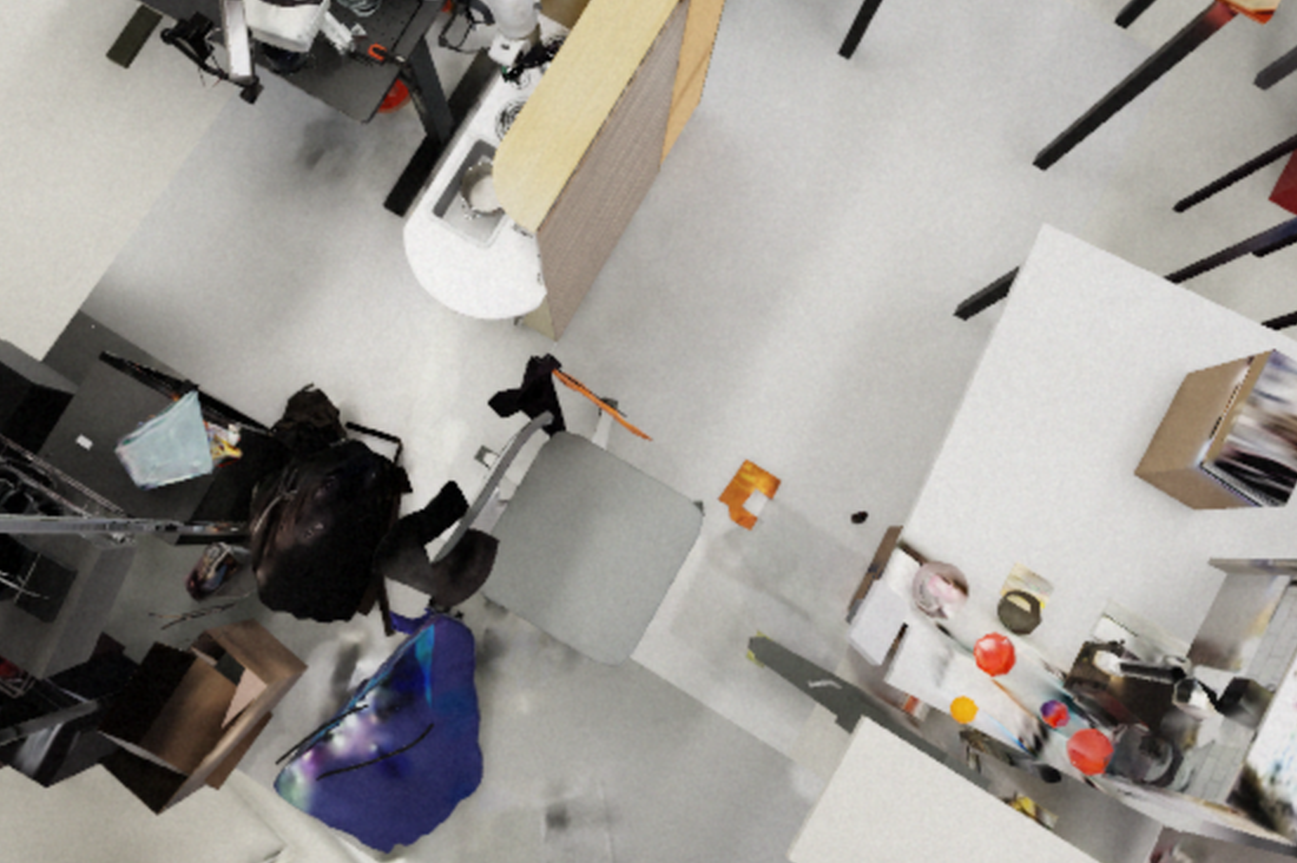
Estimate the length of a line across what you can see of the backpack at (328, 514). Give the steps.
True size ≈ 49.9 cm
Endpoints: (316, 622), (337, 441)
Size in pixels = √((337 − 316)² + (622 − 441)²) = 182 px
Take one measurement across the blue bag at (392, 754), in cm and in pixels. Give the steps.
True size ≈ 65.8 cm
Endpoints: (335, 829), (476, 646)
Size in pixels = √((476 − 335)² + (829 − 646)²) = 231 px
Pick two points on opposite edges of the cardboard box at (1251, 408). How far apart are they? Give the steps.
True size ≈ 38.6 cm
Endpoints: (1199, 508), (1281, 353)
Size in pixels = √((1281 − 1199)² + (508 − 353)²) = 175 px
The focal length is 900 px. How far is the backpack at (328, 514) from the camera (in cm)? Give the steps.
Distance from the camera = focal length × true size / size in pixels = 900 × 49.9 / 182 = 246.8 cm
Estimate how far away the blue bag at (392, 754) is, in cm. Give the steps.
Distance from the camera = focal length × true size / size in pixels = 900 × 65.8 / 231 = 256.4 cm
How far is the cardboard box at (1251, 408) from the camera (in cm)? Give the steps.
Distance from the camera = focal length × true size / size in pixels = 900 × 38.6 / 175 = 198.5 cm
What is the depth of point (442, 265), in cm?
218.3
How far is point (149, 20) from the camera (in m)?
2.838
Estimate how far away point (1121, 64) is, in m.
2.880
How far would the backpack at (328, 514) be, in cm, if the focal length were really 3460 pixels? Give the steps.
Distance from the camera = focal length × true size / size in pixels = 3460 × 49.9 / 182 = 948.6 cm
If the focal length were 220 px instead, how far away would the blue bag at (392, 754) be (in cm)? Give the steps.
Distance from the camera = focal length × true size / size in pixels = 220 × 65.8 / 231 = 62.7 cm
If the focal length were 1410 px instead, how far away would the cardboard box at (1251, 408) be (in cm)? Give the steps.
Distance from the camera = focal length × true size / size in pixels = 1410 × 38.6 / 175 = 311.0 cm
